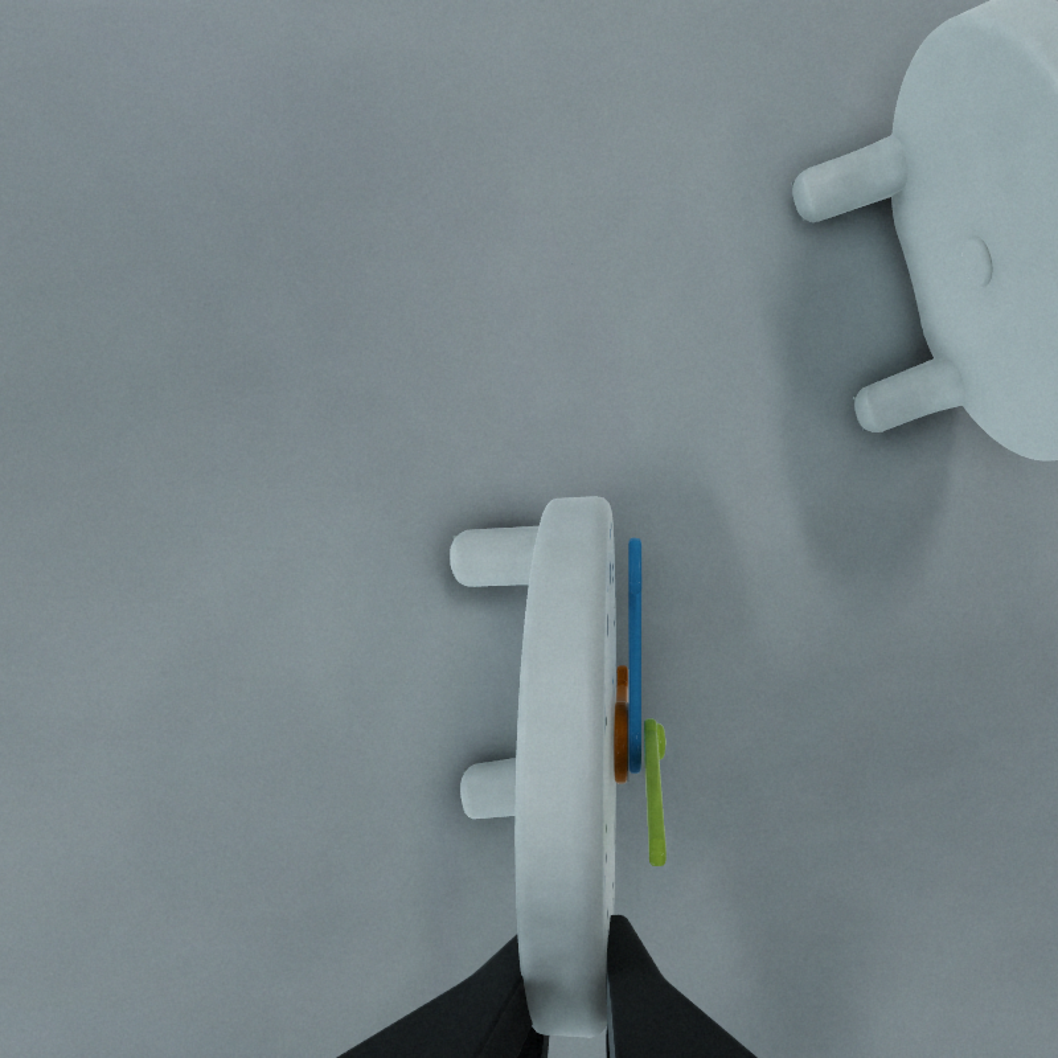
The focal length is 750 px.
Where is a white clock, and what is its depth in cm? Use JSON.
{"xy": [553, 840], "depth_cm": 9.7}
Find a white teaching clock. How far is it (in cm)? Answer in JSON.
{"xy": [1048, 212], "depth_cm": 13.4}
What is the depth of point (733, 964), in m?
0.211
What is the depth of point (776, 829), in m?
0.211
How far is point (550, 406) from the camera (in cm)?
18.0
